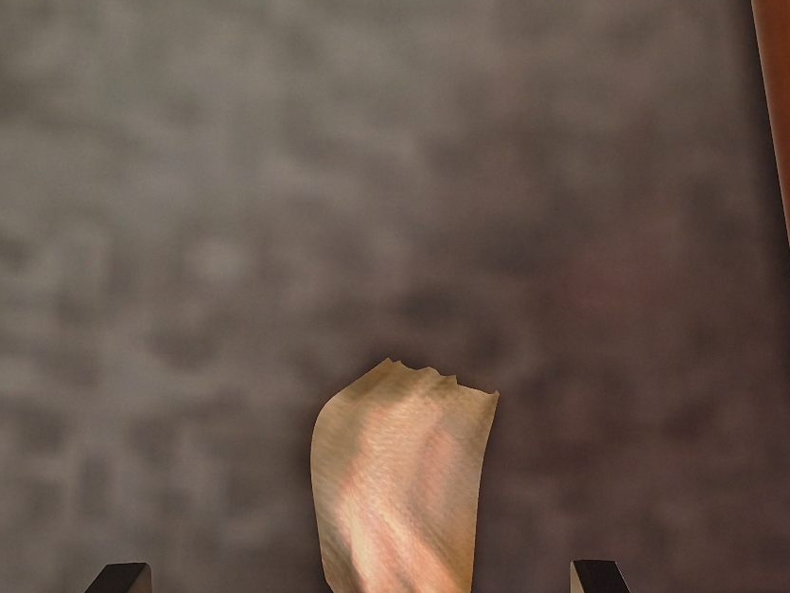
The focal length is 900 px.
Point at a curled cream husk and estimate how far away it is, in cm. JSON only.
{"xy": [377, 525], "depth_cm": 19.0}
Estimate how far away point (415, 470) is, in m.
0.191
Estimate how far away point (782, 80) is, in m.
0.167
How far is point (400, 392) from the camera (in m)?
0.191
